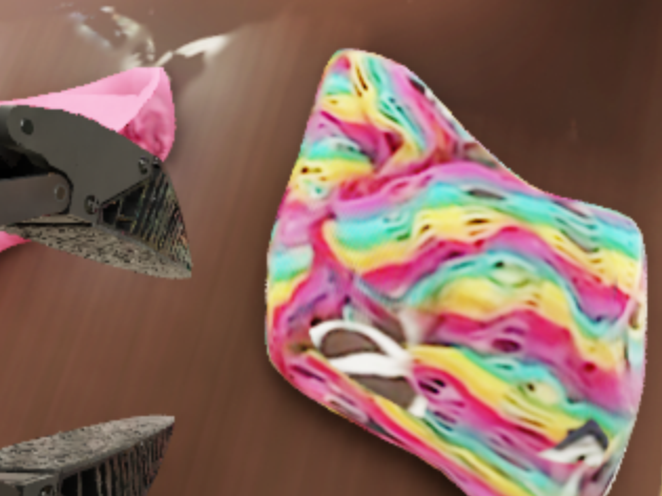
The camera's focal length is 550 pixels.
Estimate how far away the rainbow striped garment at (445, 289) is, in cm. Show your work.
Actual size ≈ 22.6 cm
Opposite edges: (288, 186), (636, 414)
Size in pixels = √((636 − 288)² + (414 − 186)²) = 416 px
Depth = focal length × actual size / size in pixels = 550 × 22.6 / 416 = 29.9 cm
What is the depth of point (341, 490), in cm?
32.1
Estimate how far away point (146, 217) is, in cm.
14.9
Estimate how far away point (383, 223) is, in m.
0.30
